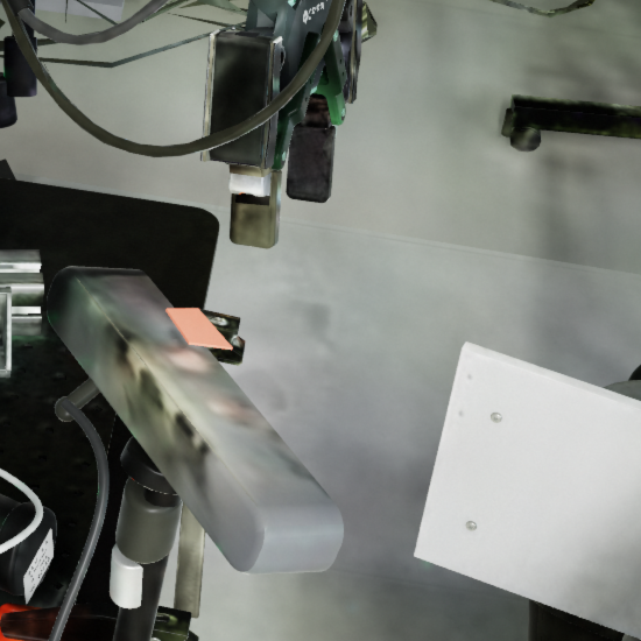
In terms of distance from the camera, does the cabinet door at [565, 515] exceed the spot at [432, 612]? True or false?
False.
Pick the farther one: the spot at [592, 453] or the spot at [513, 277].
The spot at [513, 277].
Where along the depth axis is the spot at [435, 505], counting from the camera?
About 1.56 m.
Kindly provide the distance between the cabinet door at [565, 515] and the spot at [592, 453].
About 0.06 m.
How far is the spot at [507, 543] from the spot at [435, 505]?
About 0.05 m.
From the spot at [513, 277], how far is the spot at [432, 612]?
About 0.61 m.
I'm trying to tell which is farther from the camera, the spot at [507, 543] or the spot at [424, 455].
The spot at [424, 455].
